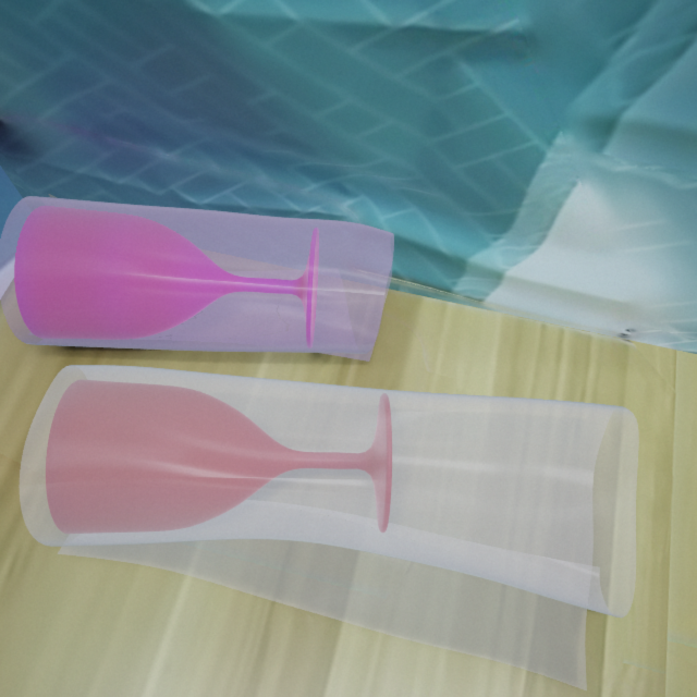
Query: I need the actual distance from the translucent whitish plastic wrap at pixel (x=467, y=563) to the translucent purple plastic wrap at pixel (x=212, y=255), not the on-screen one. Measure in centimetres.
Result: ~21.5cm
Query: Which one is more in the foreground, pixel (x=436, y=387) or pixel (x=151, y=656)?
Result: pixel (x=151, y=656)
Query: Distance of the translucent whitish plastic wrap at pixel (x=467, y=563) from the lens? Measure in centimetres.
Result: ~33.5cm
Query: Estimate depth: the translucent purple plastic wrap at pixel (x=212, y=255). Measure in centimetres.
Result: ~37.9cm
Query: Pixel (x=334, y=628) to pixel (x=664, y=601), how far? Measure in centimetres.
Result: ~18.6cm
